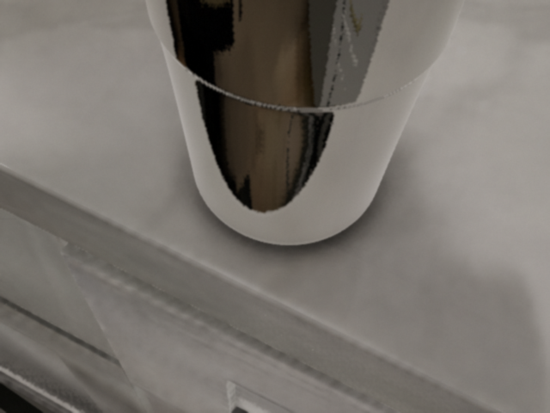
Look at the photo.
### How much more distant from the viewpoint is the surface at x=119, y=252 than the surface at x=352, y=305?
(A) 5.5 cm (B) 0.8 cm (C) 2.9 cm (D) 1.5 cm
C

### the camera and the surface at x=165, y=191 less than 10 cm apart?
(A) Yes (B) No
B

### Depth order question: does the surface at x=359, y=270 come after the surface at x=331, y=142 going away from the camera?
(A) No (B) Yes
B

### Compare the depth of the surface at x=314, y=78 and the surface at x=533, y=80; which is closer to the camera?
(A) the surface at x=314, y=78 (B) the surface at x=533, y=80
A

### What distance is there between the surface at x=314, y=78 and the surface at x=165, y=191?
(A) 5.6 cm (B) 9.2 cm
B

